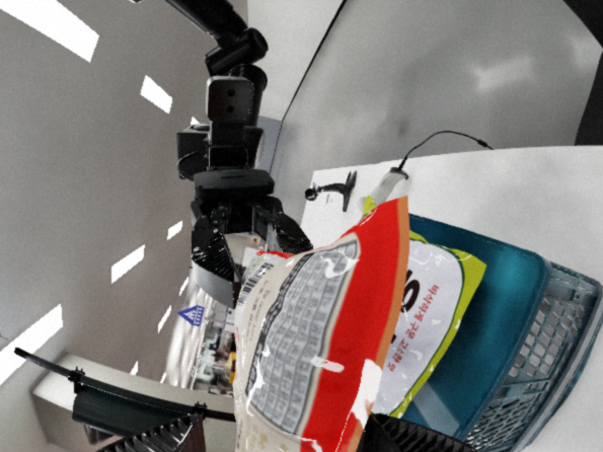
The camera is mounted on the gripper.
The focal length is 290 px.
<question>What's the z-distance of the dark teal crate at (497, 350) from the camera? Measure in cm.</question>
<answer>I'd estimate 15.5 cm.</answer>
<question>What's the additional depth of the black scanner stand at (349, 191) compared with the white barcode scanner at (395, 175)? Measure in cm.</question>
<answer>That's about 51.7 cm.</answer>
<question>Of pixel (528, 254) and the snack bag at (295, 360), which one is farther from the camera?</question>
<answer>It's pixel (528, 254).</answer>
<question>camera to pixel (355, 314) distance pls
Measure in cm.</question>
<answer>Its depth is about 7.6 cm.</answer>
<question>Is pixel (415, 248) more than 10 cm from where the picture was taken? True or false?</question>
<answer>true</answer>
